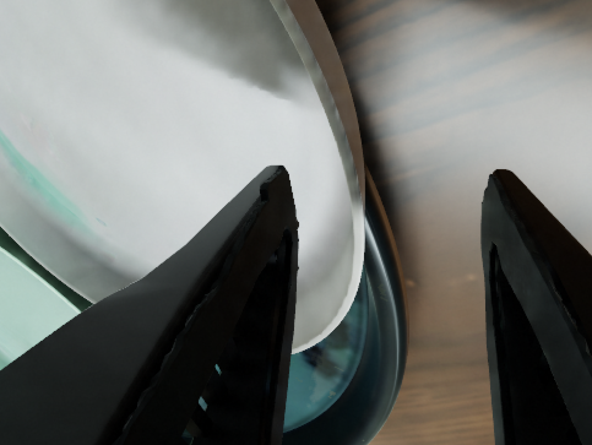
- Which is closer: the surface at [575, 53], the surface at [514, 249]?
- the surface at [514, 249]
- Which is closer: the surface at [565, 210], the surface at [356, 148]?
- the surface at [356, 148]
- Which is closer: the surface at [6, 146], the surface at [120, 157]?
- the surface at [120, 157]
